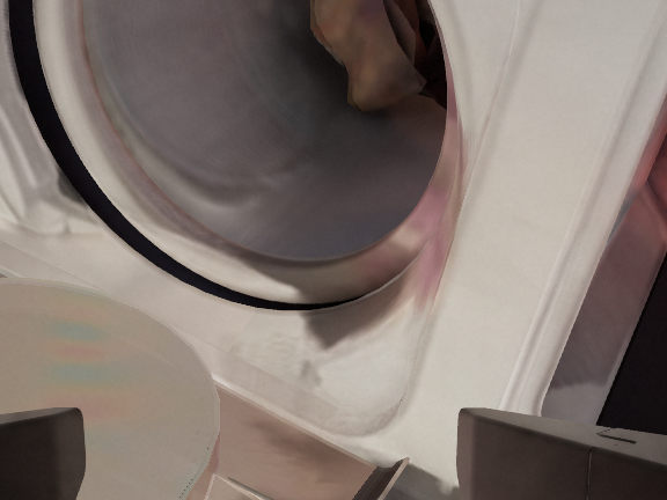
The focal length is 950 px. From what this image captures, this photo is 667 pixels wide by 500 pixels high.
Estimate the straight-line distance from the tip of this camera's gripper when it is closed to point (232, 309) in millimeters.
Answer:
293

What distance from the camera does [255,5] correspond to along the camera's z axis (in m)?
0.579

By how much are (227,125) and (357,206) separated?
90 mm

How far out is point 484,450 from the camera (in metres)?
0.122

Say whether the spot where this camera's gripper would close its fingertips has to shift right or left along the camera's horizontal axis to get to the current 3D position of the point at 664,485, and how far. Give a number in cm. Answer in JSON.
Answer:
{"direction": "right", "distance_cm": 3.5}

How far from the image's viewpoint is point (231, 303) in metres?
0.436

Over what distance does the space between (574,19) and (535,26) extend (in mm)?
12

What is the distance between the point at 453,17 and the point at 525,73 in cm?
3.3

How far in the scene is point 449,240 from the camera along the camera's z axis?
0.340 meters

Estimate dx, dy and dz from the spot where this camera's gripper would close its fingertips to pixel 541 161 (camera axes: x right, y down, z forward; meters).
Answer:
(0.075, -0.055, 0.156)

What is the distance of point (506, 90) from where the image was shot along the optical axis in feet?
0.964

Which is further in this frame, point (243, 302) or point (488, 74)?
point (243, 302)

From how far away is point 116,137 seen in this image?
1.515 feet

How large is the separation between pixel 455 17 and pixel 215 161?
0.235 meters

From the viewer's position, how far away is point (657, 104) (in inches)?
11.30

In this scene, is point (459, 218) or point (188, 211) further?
point (188, 211)

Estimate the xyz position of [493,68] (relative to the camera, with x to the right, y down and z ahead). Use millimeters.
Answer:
(52, -58, 306)

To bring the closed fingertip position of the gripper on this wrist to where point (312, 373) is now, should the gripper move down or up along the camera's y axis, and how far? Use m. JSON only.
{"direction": "down", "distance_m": 0.024}

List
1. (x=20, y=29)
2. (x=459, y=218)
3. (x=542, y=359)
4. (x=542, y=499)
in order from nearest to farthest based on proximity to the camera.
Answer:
(x=542, y=499) → (x=459, y=218) → (x=542, y=359) → (x=20, y=29)

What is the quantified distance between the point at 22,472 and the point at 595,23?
0.704ft

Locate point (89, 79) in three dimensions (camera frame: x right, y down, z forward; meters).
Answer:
(-0.116, -0.081, 0.451)

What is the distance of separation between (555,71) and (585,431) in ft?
0.652

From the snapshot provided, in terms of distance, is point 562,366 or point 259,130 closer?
point 562,366

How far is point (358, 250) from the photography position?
42.4 cm

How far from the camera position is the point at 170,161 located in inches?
19.49

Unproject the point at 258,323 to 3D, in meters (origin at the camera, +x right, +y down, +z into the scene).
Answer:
(-0.033, 0.033, 0.423)

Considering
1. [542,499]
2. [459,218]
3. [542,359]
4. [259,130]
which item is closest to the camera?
[542,499]
